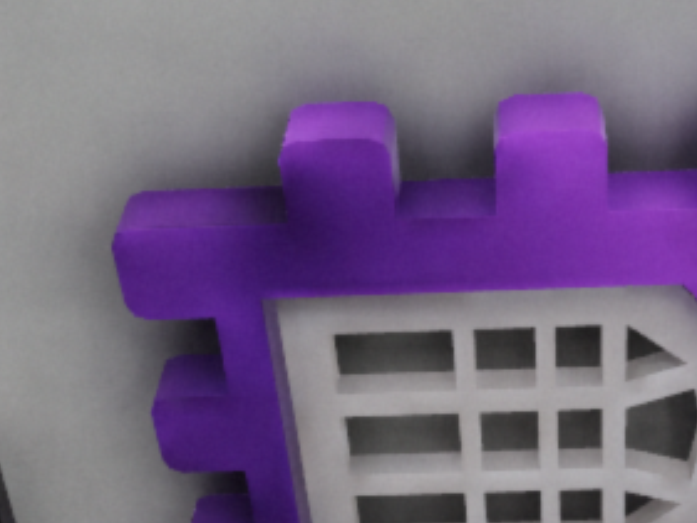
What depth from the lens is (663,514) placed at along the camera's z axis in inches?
4.24

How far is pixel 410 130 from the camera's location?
0.095 meters

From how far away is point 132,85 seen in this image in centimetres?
9.5

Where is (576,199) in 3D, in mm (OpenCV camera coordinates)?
(14, -4, 91)

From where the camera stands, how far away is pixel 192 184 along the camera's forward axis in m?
0.099

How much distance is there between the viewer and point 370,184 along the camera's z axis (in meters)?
0.091

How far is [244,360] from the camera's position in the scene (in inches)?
3.95

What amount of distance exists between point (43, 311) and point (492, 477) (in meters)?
0.035

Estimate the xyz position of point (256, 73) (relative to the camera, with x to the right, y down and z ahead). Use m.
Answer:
(-0.006, -0.012, 0.094)

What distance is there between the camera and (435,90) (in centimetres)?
9.3

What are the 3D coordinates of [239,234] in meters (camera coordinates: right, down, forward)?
(-0.007, -0.002, 0.094)

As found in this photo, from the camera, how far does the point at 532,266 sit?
94 mm

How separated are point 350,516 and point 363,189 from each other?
0.030 metres

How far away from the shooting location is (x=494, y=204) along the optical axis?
93mm
